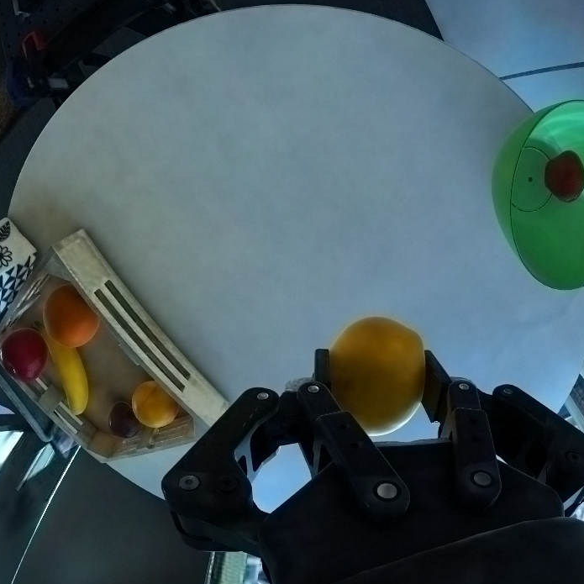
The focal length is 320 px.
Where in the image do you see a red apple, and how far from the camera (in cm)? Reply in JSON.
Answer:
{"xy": [21, 350], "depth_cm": 32.6}

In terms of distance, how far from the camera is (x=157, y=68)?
0.737ft

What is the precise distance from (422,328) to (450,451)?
260 mm

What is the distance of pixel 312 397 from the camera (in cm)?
11.2

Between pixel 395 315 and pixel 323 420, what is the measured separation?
0.815 ft

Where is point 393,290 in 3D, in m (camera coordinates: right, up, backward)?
(0.100, 0.002, -0.308)

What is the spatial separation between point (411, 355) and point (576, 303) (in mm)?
337

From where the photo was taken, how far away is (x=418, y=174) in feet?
0.831

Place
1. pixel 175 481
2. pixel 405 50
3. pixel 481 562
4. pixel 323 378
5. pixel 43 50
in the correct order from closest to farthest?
pixel 481 562, pixel 175 481, pixel 323 378, pixel 405 50, pixel 43 50

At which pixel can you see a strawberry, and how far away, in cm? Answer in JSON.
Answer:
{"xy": [565, 182], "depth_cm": 19.8}

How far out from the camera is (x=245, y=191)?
275 mm

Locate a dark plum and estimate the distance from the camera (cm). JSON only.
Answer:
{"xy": [127, 419], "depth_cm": 39.1}

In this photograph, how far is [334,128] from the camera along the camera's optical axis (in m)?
0.243

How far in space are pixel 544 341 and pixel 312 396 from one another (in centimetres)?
37.7

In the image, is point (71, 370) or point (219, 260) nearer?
point (219, 260)

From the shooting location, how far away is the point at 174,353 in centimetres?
35.7

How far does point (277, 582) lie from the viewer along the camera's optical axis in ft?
0.156

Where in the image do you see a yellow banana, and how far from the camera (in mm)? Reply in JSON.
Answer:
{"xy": [64, 361], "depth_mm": 352}

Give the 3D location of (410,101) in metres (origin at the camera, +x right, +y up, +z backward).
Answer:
(0.097, 0.159, -0.224)

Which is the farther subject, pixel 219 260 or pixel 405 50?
pixel 219 260

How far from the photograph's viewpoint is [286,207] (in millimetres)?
279
